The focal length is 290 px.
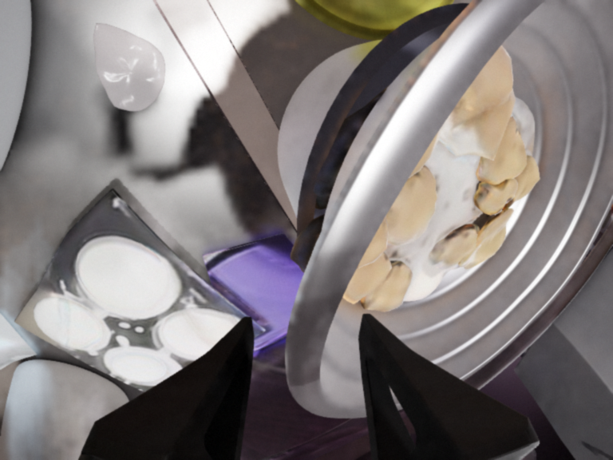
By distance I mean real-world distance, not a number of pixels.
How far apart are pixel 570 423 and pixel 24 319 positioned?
88.2 cm

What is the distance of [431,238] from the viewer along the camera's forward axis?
0.241 metres

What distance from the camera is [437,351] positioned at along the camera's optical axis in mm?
259

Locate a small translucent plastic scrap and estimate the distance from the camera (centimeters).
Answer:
(128, 74), 19.7 centimeters

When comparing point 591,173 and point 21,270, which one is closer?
point 591,173

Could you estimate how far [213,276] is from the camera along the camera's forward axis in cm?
36.5

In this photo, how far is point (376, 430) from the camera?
0.259 ft

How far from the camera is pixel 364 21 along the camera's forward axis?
245 millimetres

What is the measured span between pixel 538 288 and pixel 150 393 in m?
0.368

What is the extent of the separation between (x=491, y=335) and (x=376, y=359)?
26.8 centimetres

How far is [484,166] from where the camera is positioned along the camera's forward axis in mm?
205

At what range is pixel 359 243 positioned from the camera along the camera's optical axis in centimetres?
6.8

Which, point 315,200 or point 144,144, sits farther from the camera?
point 144,144

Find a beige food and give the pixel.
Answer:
(392,295)

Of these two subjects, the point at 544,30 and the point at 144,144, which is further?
the point at 144,144

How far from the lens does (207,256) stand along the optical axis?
13.57 inches

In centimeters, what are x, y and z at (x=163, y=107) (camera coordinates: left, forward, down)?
(13.7, 23.8, -11.7)

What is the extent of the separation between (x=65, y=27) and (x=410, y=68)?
294 mm

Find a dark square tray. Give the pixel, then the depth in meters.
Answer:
(125, 325), 0.325 meters

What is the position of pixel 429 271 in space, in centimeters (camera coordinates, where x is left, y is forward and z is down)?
(-12.2, 26.8, 4.1)
